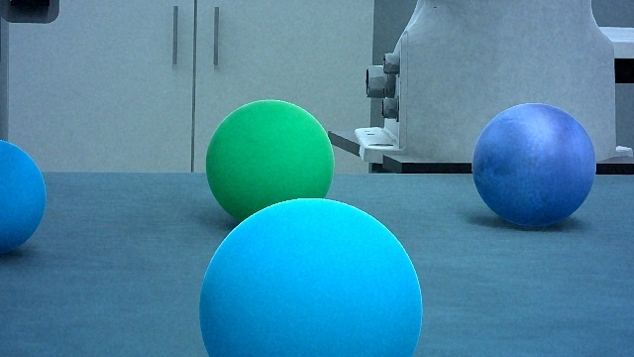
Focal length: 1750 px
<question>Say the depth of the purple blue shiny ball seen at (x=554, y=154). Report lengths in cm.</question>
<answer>About 85.9 centimetres.</answer>
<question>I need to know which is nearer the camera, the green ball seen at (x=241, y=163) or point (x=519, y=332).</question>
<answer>That's point (x=519, y=332).</answer>
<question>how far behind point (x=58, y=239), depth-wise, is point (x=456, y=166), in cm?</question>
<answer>Roughly 30.6 centimetres.</answer>
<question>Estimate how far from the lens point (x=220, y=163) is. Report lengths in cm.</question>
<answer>Point (x=220, y=163) sits about 83.8 centimetres away.</answer>
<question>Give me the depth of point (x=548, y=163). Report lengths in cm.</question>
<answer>About 85.8 centimetres.</answer>
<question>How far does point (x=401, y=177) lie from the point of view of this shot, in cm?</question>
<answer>That's 107.6 centimetres.</answer>
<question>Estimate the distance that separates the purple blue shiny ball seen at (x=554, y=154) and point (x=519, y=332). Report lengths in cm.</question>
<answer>It's about 24.9 centimetres.</answer>
